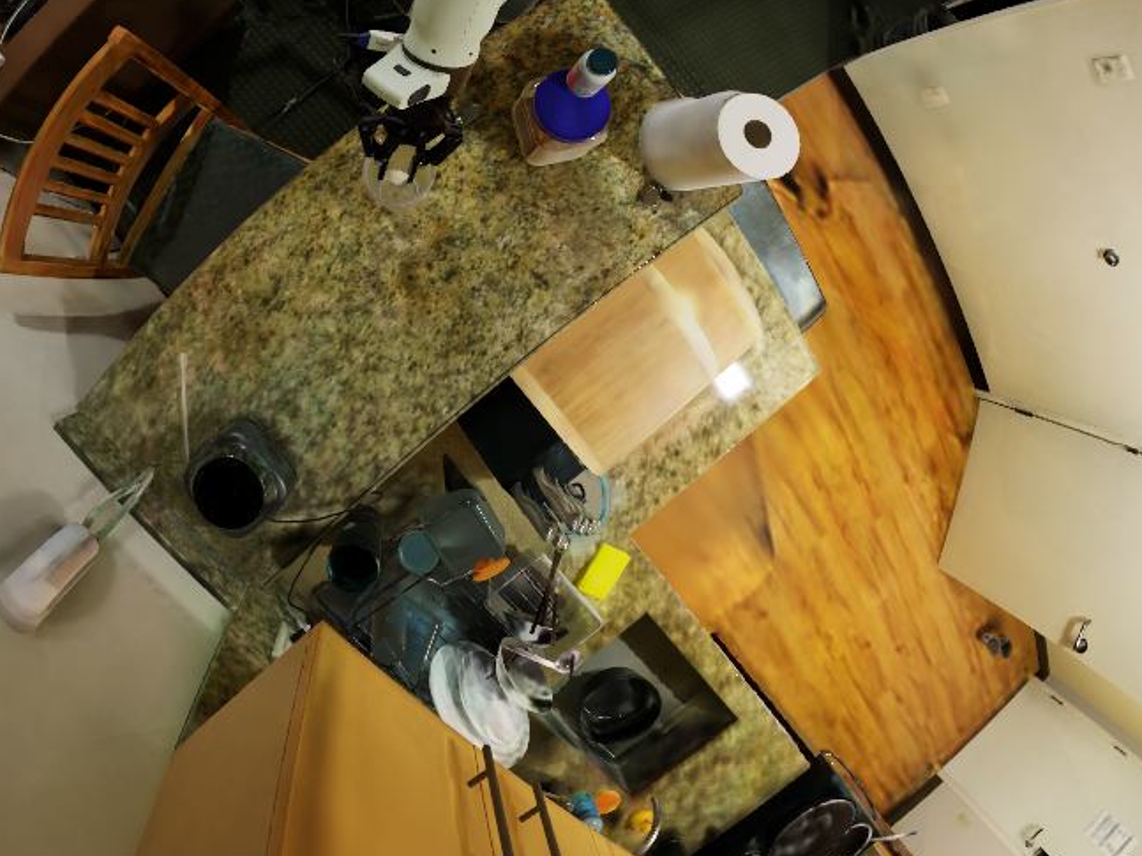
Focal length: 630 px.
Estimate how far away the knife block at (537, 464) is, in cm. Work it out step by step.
True span ≈ 12.6 cm
Opposite edges: (505, 490), (566, 443)
Apparent span = √((566 − 505)² + (490 − 443)²) = 77 px
Distance from the camera = focal length × true span ÷ apparent span = 630 × 12.6 ÷ 77 = 103.1 cm
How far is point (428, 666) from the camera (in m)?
1.34
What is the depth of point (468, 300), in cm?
101.1
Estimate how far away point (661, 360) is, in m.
1.21
